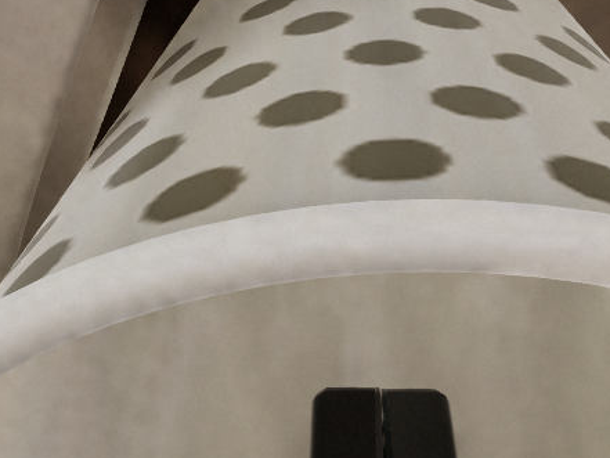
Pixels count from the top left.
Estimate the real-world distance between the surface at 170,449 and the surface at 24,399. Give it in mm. 30
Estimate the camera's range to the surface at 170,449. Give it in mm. 126
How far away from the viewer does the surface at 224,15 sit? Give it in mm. 102
